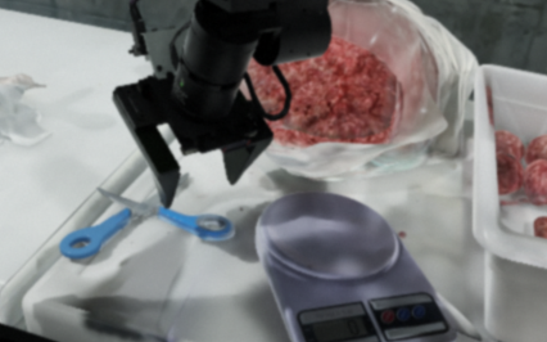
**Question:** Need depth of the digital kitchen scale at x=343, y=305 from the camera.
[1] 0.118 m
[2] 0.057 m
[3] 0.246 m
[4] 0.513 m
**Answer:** [4]

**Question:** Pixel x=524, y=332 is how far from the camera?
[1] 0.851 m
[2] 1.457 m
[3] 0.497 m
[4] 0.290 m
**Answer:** [3]

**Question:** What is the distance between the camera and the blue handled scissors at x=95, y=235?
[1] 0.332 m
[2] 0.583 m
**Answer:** [2]

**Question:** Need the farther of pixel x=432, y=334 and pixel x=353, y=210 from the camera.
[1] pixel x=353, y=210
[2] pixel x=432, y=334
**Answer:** [1]

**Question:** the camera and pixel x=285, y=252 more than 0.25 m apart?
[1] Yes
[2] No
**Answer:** [1]

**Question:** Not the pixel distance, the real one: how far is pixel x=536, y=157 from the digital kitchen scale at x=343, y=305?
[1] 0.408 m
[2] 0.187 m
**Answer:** [1]

